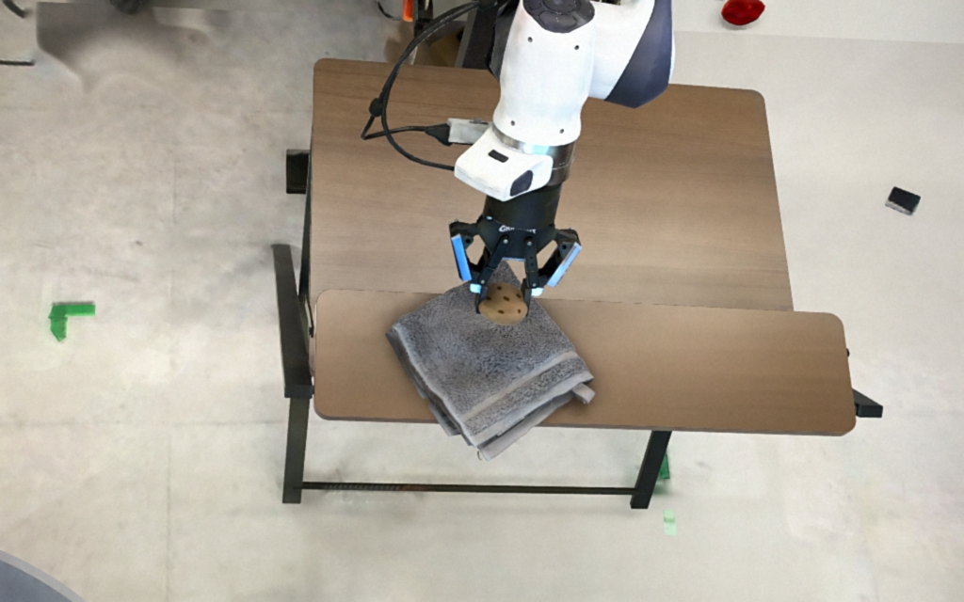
(1) Before the grasp: does the beige spotted ball at pixel (501, 294) fit within a 0.072 feet grip aperture? (Y/N)
Solution: N
